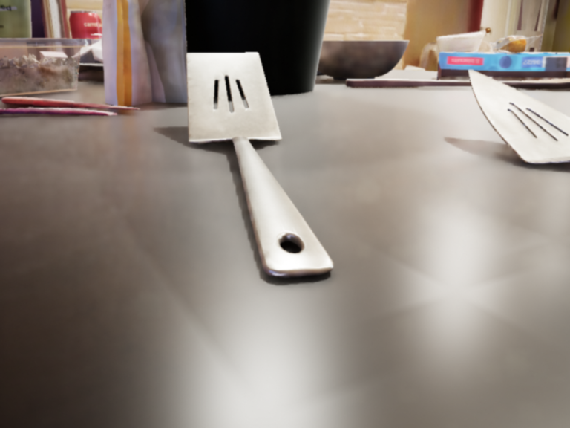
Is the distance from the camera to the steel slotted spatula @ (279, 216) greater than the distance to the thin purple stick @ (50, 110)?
no
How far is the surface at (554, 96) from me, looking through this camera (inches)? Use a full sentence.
The surface at (554, 96) lies at roughly 21.7 inches from the camera.
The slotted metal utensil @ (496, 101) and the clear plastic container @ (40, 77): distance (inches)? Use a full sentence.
The vector from the slotted metal utensil @ (496, 101) to the clear plastic container @ (40, 77) has a length of 20.5 inches.
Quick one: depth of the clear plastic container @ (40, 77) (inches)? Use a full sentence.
The z-distance from the camera to the clear plastic container @ (40, 77) is 23.4 inches.
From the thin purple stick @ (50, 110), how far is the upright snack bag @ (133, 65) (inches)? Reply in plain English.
Straight-line distance, the thin purple stick @ (50, 110) to the upright snack bag @ (133, 65): 3.5 inches.
